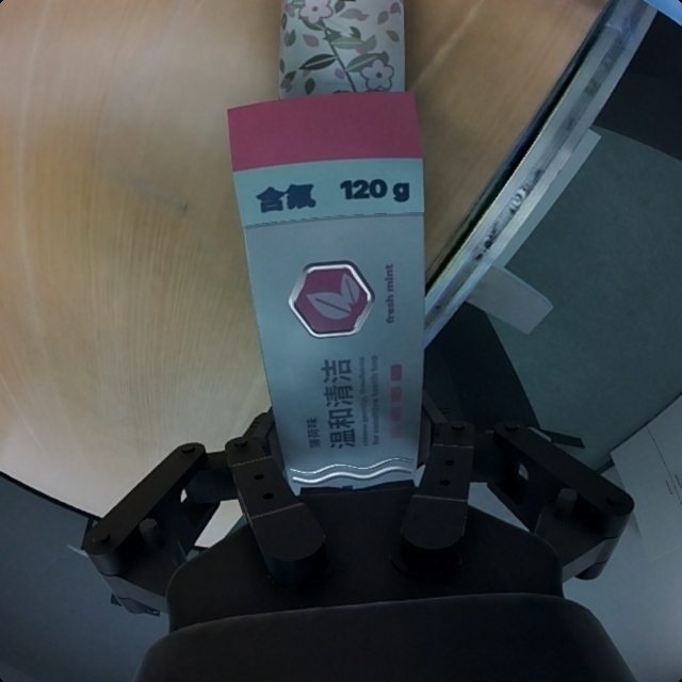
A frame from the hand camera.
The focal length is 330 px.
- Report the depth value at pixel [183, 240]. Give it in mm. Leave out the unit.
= 152
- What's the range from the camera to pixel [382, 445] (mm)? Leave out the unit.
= 128
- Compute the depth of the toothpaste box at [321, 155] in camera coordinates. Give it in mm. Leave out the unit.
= 86
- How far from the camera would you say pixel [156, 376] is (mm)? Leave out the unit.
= 223
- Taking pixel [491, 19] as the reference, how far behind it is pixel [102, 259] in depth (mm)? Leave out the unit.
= 73
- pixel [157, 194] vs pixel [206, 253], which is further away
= pixel [206, 253]
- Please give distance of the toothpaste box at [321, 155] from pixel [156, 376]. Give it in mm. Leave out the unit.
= 209
